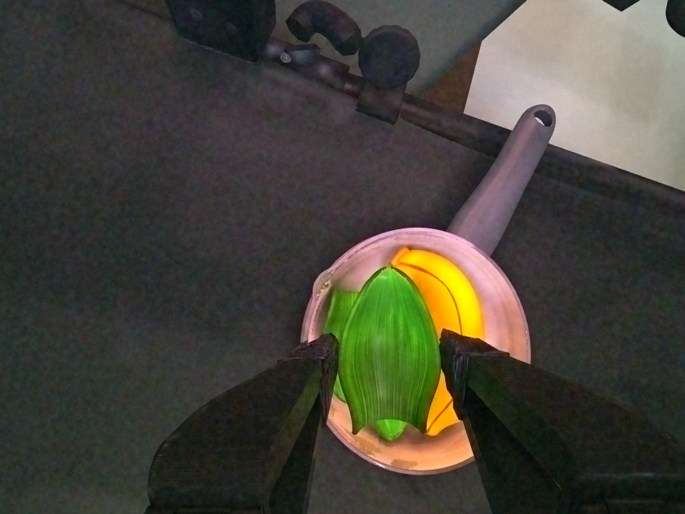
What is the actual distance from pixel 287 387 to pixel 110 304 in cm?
14.6

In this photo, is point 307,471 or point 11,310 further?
point 11,310

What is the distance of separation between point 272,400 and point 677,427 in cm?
27.7

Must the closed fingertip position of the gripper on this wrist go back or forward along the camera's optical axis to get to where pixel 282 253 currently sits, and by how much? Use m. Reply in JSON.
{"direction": "forward", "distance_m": 0.071}

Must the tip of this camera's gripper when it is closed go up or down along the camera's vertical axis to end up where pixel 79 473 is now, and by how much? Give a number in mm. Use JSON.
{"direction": "down", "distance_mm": 70}

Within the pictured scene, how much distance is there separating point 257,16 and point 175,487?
19.4 cm

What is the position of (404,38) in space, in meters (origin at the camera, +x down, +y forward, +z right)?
(-0.108, 0.198, 0.031)

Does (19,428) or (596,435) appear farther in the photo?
(19,428)

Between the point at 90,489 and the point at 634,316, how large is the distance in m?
0.31

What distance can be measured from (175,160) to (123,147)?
0.085ft

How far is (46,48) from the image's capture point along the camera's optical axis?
21.2 cm

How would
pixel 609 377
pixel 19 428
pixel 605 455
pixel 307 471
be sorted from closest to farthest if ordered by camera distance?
pixel 605 455
pixel 307 471
pixel 19 428
pixel 609 377

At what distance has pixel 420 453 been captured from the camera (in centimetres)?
19.5

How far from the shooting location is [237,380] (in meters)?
0.21

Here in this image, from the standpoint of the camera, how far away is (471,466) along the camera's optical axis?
0.22 m

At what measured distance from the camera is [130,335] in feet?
0.66

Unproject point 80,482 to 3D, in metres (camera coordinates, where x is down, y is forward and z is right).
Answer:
(0.105, 0.192, -0.121)

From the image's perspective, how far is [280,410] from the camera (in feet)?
0.28

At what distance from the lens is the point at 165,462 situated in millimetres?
69

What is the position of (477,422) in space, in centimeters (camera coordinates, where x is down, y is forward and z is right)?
(4.9, 11.6, 4.0)

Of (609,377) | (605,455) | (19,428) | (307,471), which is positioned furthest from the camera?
(609,377)

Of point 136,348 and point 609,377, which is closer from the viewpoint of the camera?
point 136,348

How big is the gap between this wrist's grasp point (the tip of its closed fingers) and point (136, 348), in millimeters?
130

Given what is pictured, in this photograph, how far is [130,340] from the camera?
0.20m

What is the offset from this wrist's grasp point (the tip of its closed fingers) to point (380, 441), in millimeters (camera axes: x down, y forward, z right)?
(61, 53, 3)

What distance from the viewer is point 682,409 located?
239mm

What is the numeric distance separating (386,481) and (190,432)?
6.63 inches
